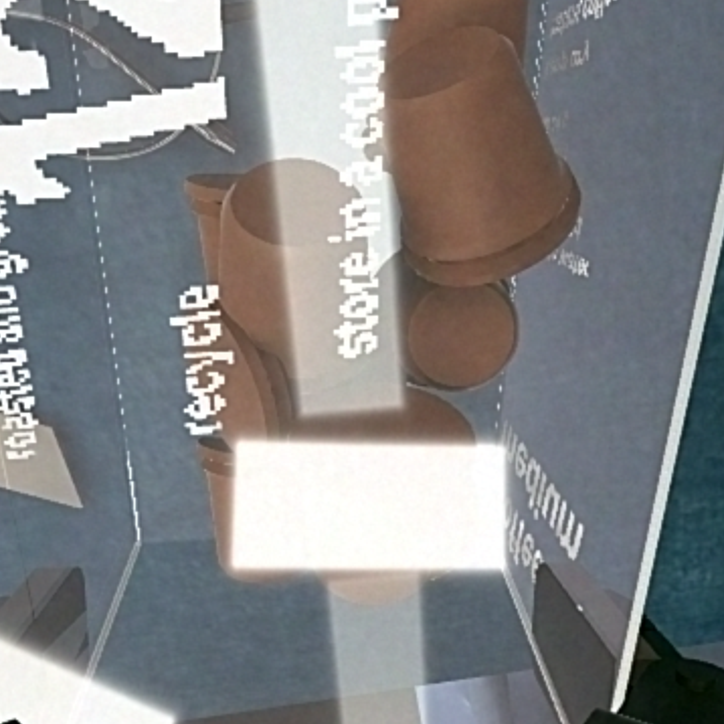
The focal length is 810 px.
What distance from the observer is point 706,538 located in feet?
0.828

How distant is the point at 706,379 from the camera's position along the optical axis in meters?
0.234

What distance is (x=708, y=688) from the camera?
0.097 m

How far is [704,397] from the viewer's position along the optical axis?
0.236 meters
